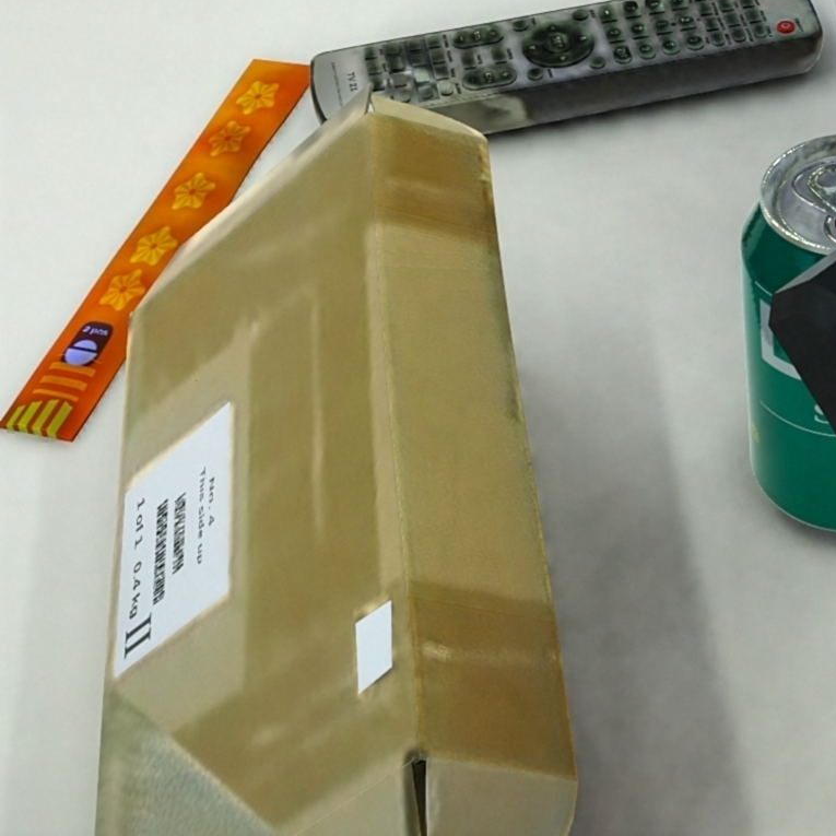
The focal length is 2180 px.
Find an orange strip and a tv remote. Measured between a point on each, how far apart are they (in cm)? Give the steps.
Orange strip: at (189, 189), depth ~ 85.5 cm
Tv remote: at (519, 87), depth ~ 85.5 cm
Difference in the image plane ~ 13.6 cm
Depth difference = 85.5 - 85.5 = 0.0 cm
Distance = sqrt(difference in the image plane**2 + depth difference**2) = sqrt(13.6**2 + 0.0**2) = 13.6 cm
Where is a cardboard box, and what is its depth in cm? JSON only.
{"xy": [301, 552], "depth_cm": 58.8}
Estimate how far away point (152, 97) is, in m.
0.910
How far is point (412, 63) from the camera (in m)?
0.869
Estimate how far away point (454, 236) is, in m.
0.663
